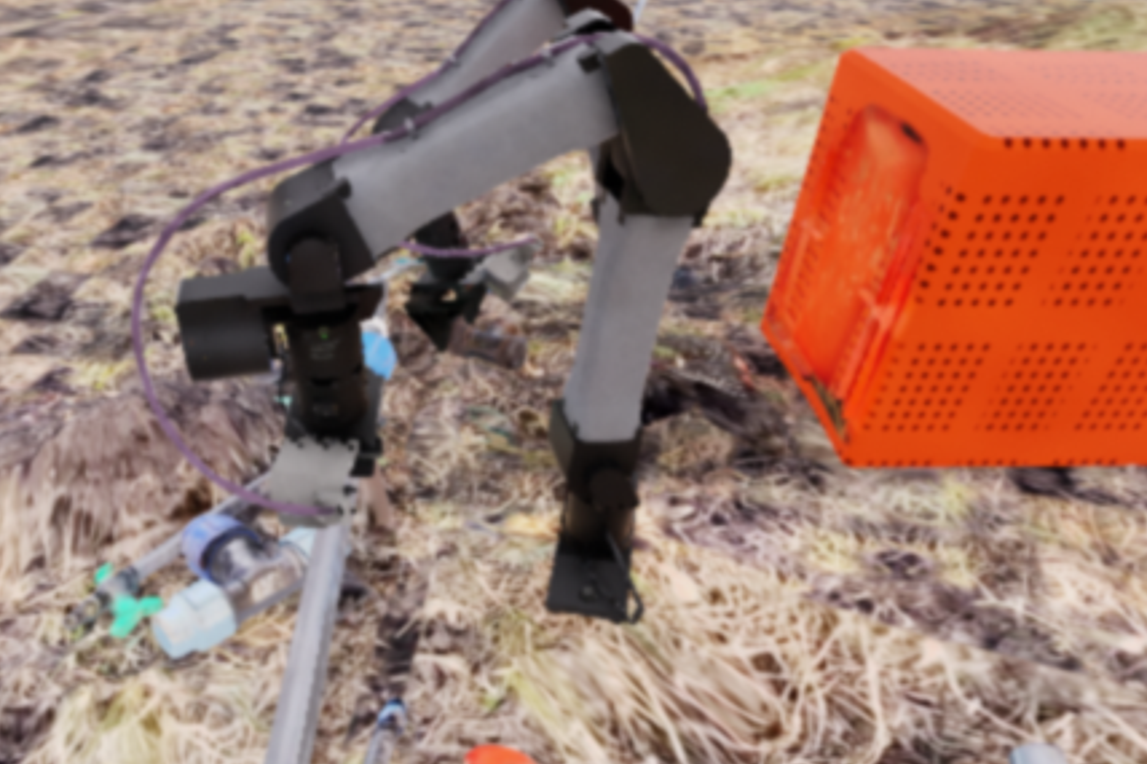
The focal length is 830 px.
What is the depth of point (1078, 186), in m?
0.725
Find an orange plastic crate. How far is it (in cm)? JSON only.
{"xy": [1033, 213], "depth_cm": 73.9}
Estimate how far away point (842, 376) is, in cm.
93.6
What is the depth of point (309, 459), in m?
0.639
